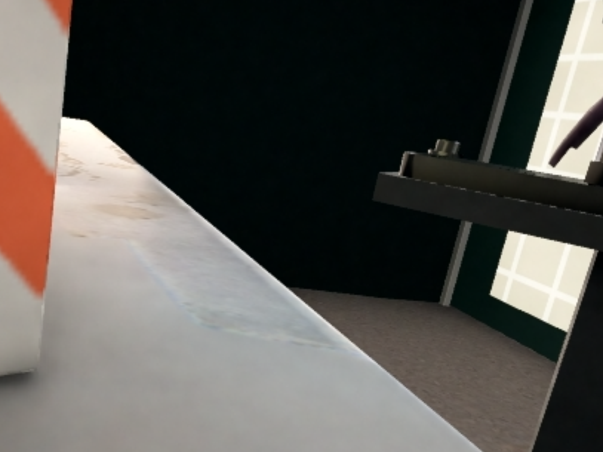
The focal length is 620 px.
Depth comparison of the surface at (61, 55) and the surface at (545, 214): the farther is the surface at (545, 214).
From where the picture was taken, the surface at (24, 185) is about 5.7 centimeters away.
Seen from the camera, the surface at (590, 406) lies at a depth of 27.1 centimeters.
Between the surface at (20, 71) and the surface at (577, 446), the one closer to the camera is the surface at (20, 71).
